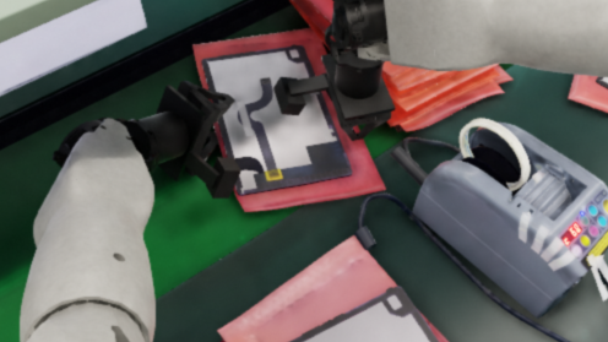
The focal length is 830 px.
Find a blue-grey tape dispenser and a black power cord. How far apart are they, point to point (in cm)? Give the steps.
Blue-grey tape dispenser: pixel (565, 224), depth: about 87.9 cm
Black power cord: pixel (365, 243), depth: about 96.4 cm
Gap in the image plane: about 20.6 cm
Depth gap = 96.4 - 87.9 = 8.5 cm
Total distance = sqrt(gap in the image plane^2 + depth gap^2) = sqrt(20.6^2 + 8.5^2) = 22.3 cm
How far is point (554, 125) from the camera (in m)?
1.146
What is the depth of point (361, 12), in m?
0.923
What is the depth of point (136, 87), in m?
1.159
